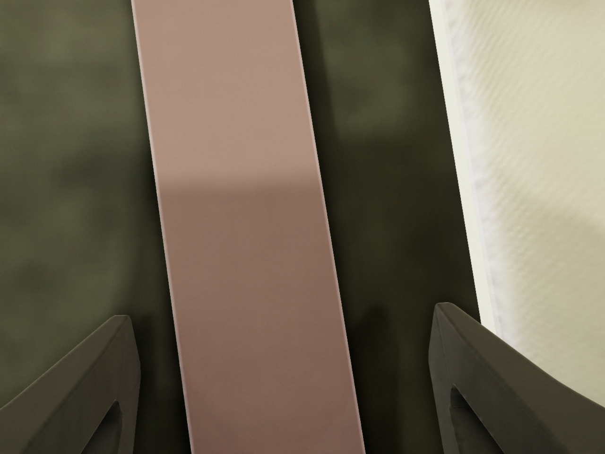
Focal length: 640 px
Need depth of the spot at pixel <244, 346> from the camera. Seen from the camera, the spot at pixel <244, 346> lies at a depth of 11.2 centimetres.
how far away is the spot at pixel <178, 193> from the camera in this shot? The spot at pixel <178, 193> appears at a camera distance of 11.4 centimetres.
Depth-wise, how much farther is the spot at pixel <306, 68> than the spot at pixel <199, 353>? The additional distance from the camera to the spot at pixel <306, 68>, beyond the spot at pixel <199, 353>, is 2.9 centimetres.
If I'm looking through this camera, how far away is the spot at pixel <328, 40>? The range from the camera to the spot at pixel <328, 40> is 14.2 centimetres.
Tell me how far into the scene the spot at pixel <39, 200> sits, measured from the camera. The spot at pixel <39, 200> appears at a camera distance of 13.0 centimetres.
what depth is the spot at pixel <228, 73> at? The scene depth at the spot at pixel <228, 73> is 11.8 centimetres.
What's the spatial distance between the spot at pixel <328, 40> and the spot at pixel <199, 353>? The distance from the spot at pixel <328, 40> to the spot at pixel <199, 353> is 7.5 centimetres.
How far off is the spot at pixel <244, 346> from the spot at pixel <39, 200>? The real-world distance between the spot at pixel <39, 200> and the spot at pixel <244, 346> is approximately 5.4 centimetres.
